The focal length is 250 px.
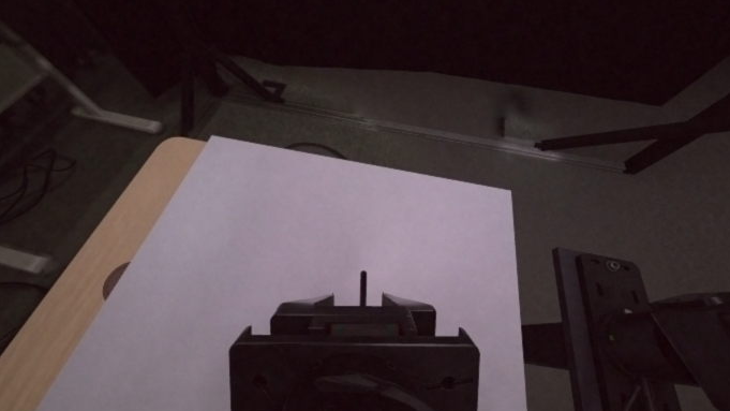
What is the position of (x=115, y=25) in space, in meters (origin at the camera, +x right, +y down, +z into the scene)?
(-1.212, -0.866, 1.184)

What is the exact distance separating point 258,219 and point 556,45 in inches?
72.38

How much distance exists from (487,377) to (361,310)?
0.839 ft

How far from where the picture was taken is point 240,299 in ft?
1.027

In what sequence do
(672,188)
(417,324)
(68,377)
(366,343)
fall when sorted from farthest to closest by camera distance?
(672,188), (68,377), (417,324), (366,343)

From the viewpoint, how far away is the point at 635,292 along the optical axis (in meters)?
0.316

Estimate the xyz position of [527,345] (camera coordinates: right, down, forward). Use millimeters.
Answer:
(249, 216, 402)

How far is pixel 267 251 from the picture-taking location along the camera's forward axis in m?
0.342

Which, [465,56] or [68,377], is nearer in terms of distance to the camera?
[68,377]

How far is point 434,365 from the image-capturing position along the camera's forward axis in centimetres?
10.3

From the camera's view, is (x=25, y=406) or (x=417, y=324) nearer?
(x=417, y=324)

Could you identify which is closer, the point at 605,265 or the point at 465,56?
the point at 605,265

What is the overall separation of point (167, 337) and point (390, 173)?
0.359 m

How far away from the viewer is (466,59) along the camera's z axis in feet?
5.131

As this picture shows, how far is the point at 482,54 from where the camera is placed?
1.528 m

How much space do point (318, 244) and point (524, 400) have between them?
0.291 m

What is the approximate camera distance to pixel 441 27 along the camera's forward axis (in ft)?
4.753

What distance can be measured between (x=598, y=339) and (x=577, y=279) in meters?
0.069

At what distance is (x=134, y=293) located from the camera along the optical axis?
0.311 m

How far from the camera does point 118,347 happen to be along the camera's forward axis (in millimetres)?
284

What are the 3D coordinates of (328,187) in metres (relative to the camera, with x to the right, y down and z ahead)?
(-0.059, -0.027, 0.393)

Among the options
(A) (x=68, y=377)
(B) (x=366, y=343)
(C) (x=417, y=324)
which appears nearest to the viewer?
(B) (x=366, y=343)

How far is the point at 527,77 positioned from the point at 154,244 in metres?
1.988
